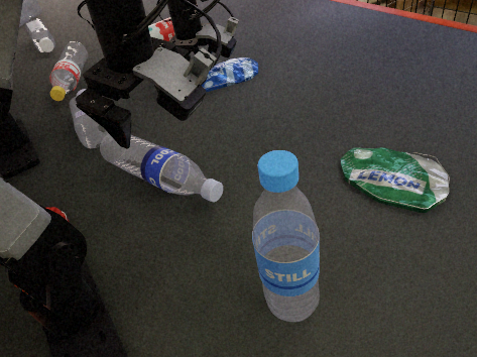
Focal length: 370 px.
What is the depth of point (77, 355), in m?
0.402
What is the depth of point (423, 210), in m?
0.464
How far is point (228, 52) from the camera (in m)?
0.737
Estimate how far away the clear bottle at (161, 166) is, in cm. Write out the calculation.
Physical span: about 5.8 cm
Edge pixels: (153, 184), (170, 150)
Span in the image = sqrt((170 - 153)^2 + (184 - 150)^2) = 38 px
Depth = focal length * physical span / span in the image = 370 * 5.8 / 38 = 56.5 cm
